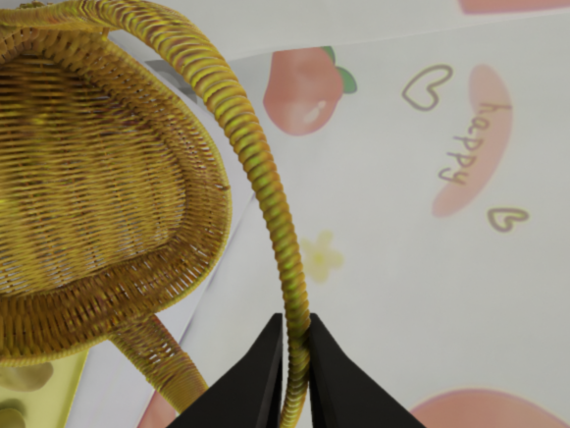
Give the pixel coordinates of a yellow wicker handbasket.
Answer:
(43, 111)

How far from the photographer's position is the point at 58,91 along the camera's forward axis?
0.25 meters

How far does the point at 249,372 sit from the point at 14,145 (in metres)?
0.29

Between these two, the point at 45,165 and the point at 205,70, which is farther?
the point at 45,165

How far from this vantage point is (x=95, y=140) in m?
0.28

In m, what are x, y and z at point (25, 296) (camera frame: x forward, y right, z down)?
(0.266, -0.238, 0.076)

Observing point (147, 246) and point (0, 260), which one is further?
point (147, 246)

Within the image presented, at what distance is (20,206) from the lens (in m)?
0.25

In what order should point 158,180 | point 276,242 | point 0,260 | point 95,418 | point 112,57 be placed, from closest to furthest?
point 276,242
point 112,57
point 0,260
point 158,180
point 95,418

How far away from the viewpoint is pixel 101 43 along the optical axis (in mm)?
202

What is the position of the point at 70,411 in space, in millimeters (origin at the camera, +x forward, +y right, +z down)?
(380, -284, 261)

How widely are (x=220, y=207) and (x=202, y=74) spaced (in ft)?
0.79

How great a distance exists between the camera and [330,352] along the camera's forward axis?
0.250 feet

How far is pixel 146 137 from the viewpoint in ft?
1.00

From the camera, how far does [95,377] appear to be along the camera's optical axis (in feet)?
1.29

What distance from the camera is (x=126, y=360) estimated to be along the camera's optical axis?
41.7 cm

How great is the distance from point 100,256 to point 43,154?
10.9cm

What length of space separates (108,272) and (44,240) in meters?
0.07
